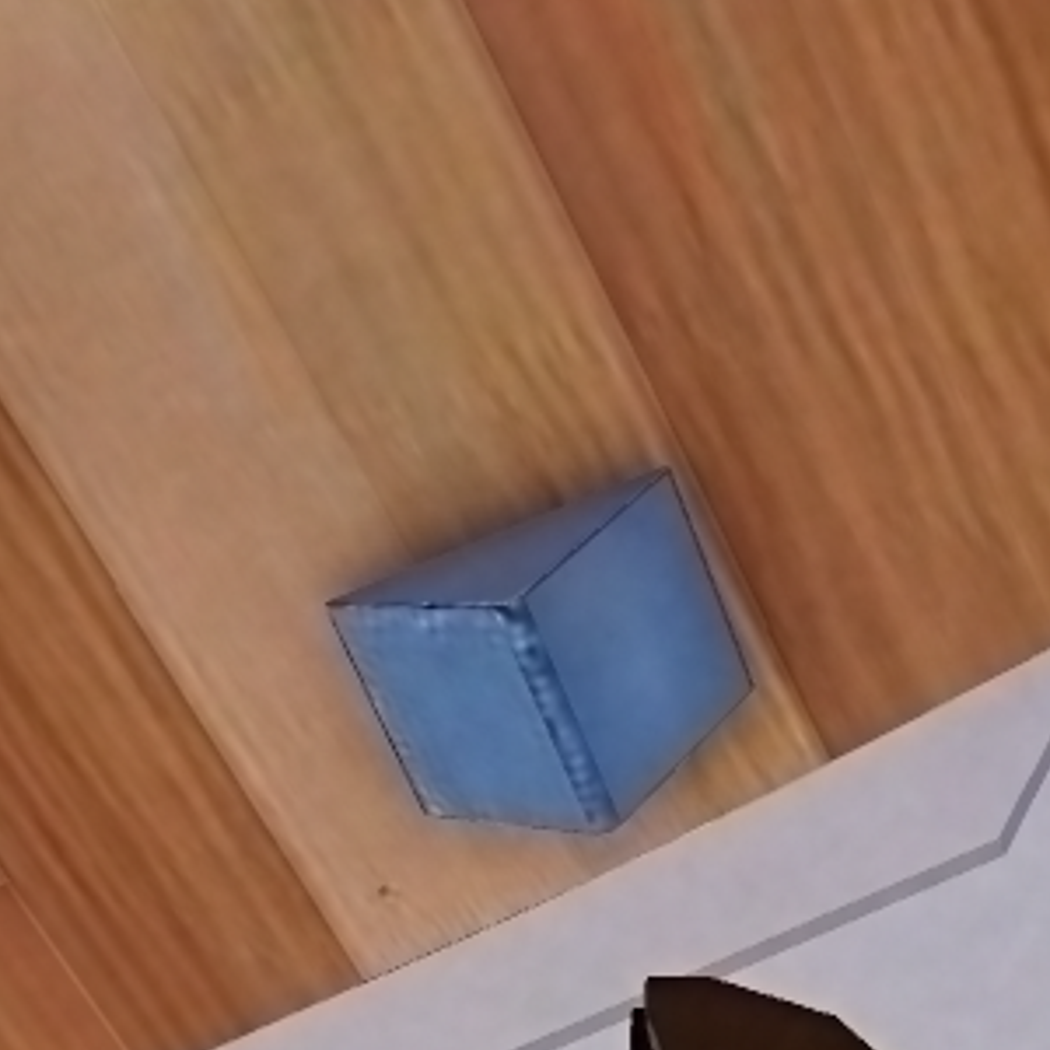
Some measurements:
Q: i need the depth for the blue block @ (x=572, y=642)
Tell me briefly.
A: 0.196 meters.
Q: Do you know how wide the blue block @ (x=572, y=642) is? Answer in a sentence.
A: It measures about 0.040 meters.
